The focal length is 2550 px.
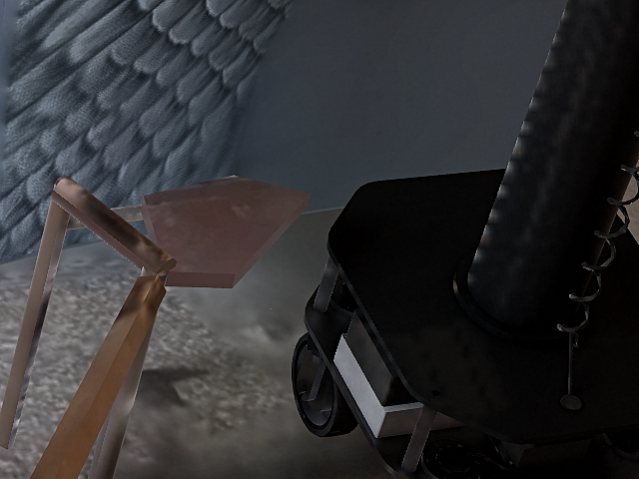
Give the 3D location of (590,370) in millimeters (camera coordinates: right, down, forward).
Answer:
(363, 176, 3412)

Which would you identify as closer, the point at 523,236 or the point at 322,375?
the point at 523,236

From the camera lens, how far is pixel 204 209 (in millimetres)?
3352

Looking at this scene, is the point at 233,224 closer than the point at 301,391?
Yes

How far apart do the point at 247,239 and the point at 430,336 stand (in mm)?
282

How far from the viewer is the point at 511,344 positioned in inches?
134.42

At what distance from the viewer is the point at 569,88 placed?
318.9 cm

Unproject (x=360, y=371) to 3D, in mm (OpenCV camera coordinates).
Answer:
(56, 179, 3445)

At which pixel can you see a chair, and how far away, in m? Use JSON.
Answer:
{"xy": [180, 245], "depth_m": 3.286}

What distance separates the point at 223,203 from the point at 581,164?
1.577ft

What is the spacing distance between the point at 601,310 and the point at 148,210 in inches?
25.75

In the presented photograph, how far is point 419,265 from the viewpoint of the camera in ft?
11.460

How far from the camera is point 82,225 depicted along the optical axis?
11.010 ft

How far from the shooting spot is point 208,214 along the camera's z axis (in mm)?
3346

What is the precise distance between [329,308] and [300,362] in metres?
0.200

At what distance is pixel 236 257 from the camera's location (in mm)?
3294

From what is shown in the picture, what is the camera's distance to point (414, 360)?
10.976 ft

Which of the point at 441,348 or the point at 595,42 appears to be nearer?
the point at 595,42
